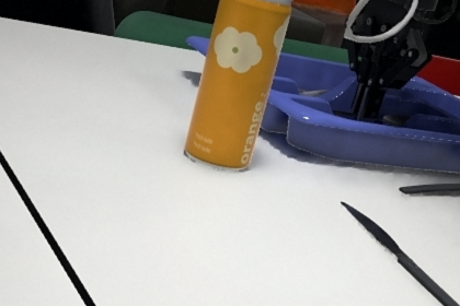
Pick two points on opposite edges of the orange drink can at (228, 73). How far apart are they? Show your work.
Physical size ≈ 5.6 cm
Opposite edges: (203, 67), (271, 84)
Apparent size = √((271 − 203)² + (84 − 67)²) = 70 px
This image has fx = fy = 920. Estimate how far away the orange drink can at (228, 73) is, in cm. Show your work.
Depth = focal length × physical size ÷ apparent size = 920 × 5.6 ÷ 70 = 73.6 cm
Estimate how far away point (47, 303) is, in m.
0.468
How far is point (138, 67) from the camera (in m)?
1.022
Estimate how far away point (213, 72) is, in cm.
73.4
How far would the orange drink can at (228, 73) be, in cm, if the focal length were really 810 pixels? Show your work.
Depth = focal length × physical size ÷ apparent size = 810 × 5.6 ÷ 70 = 64.8 cm
